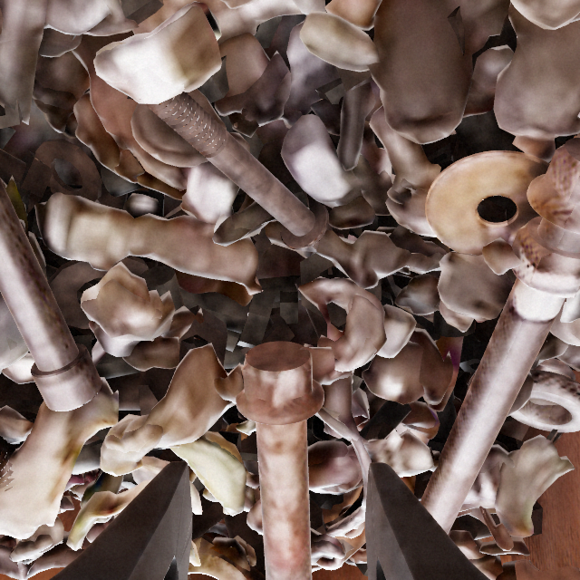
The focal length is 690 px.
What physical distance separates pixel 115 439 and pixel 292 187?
0.203ft

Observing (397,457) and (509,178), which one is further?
(397,457)

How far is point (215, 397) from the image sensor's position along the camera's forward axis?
5.52 inches

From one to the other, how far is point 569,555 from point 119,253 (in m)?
0.135

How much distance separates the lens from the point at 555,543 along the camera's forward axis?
18.4 cm

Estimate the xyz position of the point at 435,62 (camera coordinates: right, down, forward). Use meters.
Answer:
(0.023, -0.037, 0.111)

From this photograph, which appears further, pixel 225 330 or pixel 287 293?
pixel 287 293

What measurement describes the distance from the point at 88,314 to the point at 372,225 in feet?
0.228

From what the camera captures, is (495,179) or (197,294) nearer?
(495,179)

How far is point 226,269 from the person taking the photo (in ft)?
0.469

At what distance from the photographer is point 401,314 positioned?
0.481 ft

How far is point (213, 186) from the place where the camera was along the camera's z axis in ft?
0.445

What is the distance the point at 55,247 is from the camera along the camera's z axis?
0.434ft

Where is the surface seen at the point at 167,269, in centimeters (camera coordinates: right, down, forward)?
(-2.6, -0.4, 14.5)

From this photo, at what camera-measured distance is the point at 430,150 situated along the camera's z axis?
13.8 cm

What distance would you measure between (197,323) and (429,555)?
0.077m

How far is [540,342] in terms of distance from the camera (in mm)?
123
